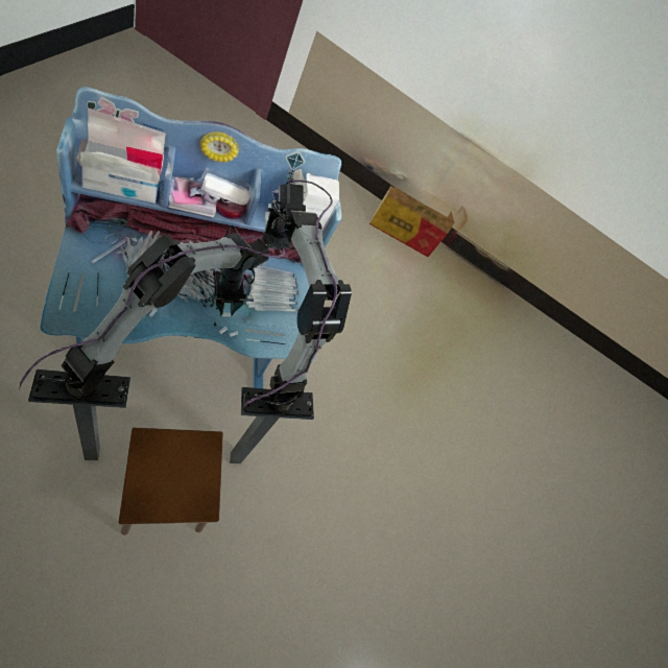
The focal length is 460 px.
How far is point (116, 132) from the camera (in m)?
1.21
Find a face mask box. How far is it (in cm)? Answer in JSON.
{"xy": [120, 133], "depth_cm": 121.2}
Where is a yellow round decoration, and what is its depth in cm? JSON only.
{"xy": [223, 152], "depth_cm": 128.9}
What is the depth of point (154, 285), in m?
0.94
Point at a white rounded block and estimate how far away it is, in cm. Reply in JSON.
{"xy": [232, 195], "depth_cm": 135.1}
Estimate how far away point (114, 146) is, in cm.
124.6
